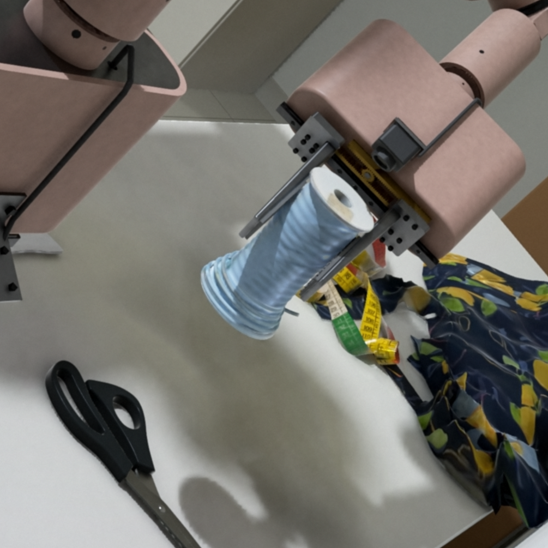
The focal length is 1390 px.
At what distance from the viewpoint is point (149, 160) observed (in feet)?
4.34

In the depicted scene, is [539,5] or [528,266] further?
[528,266]

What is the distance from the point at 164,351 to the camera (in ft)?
3.64

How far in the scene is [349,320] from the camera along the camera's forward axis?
1351 mm

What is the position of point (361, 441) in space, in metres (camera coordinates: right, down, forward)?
(0.078, 0.149, 1.239)

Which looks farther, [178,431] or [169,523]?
[178,431]

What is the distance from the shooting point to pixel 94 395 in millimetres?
985

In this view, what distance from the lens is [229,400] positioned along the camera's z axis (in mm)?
1128

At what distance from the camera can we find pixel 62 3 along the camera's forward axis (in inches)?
22.19

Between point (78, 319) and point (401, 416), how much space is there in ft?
1.31

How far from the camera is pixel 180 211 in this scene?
129.7cm

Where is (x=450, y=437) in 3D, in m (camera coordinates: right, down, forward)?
(0.165, 0.153, 1.309)

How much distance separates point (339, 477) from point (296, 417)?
0.06 metres

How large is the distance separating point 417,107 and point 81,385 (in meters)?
0.30

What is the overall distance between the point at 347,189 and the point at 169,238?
37.3cm

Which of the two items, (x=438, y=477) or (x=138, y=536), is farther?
(x=438, y=477)

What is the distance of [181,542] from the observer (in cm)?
94.5
